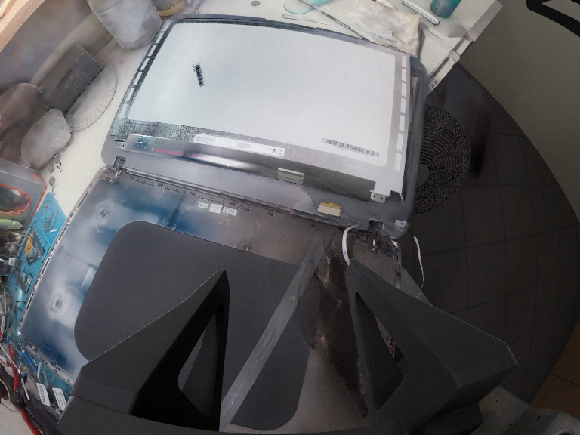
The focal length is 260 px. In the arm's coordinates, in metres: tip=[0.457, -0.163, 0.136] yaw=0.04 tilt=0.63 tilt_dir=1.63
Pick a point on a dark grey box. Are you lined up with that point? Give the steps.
Dark grey box: pixel (66, 91)
Spot straight below the gripper: (288, 258)
Gap right in the picture ≈ -0.342 m
Gap up in the picture ≈ 0.249 m
Picture right, in the arm's axes = (cos(yaw), sin(yaw)) = (cos(0.04), sin(0.04)) = (0.999, 0.040)
Picture up, in the arm's axes = (-sin(yaw), cos(yaw)) = (-0.040, 0.999)
Move = gap right · picture right + gap up · picture up = -0.342 · (0.999, 0.040) + 0.249 · (-0.040, 0.999) = (-0.352, 0.235) m
Goal = tip + move = (0.457, -0.163) + (-0.352, 0.235) = (0.105, 0.072) m
Length of the move = √((-0.352)² + 0.235²) = 0.423 m
Lined up (within 0.02 m)? 0.423 ≥ 0.02, so no
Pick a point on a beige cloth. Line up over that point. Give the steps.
Beige cloth: pixel (361, 14)
Spot straight below the gripper: (288, 258)
Gap right in the picture ≈ 0.120 m
Gap up in the picture ≈ 0.345 m
Picture right, in the arm's axes = (cos(yaw), sin(yaw)) = (cos(0.04), sin(0.04)) = (0.999, 0.040)
Picture up, in the arm's axes = (-sin(yaw), cos(yaw)) = (-0.040, 0.999)
Move = gap right · picture right + gap up · picture up = 0.120 · (0.999, 0.040) + 0.345 · (-0.040, 0.999) = (0.106, 0.349) m
Goal = tip + move = (0.457, -0.163) + (0.106, 0.349) = (0.563, 0.186) m
Length of the move = √(0.106² + 0.349²) = 0.365 m
Lined up already (within 0.02 m)? 0.365 ≥ 0.02, so no
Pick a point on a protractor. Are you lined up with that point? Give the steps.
Protractor: pixel (102, 91)
Spot straight below the gripper: (288, 258)
Gap right in the picture ≈ -0.276 m
Gap up in the picture ≈ 0.244 m
Picture right, in the arm's axes = (cos(yaw), sin(yaw)) = (cos(0.04), sin(0.04)) = (0.999, 0.040)
Picture up, in the arm's axes = (-sin(yaw), cos(yaw)) = (-0.040, 0.999)
Move = gap right · picture right + gap up · picture up = -0.276 · (0.999, 0.040) + 0.244 · (-0.040, 0.999) = (-0.285, 0.233) m
Goal = tip + move = (0.457, -0.163) + (-0.285, 0.233) = (0.172, 0.070) m
Length of the move = √((-0.285)² + 0.233²) = 0.368 m
Lined up (within 0.02 m)? 0.368 ≥ 0.02, so no
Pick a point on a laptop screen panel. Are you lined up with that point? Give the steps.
Laptop screen panel: pixel (200, 66)
Spot straight below the gripper: (288, 258)
Gap right in the picture ≈ -0.103 m
Gap up in the picture ≈ 0.230 m
Picture right, in the arm's axes = (cos(yaw), sin(yaw)) = (cos(0.04), sin(0.04)) = (0.999, 0.040)
Picture up, in the arm's axes = (-sin(yaw), cos(yaw)) = (-0.040, 0.999)
Move = gap right · picture right + gap up · picture up = -0.103 · (0.999, 0.040) + 0.230 · (-0.040, 0.999) = (-0.112, 0.226) m
Goal = tip + move = (0.457, -0.163) + (-0.112, 0.226) = (0.345, 0.063) m
Length of the move = √((-0.112)² + 0.226²) = 0.252 m
Lined up (within 0.02 m)? 0.252 ≥ 0.02, so no
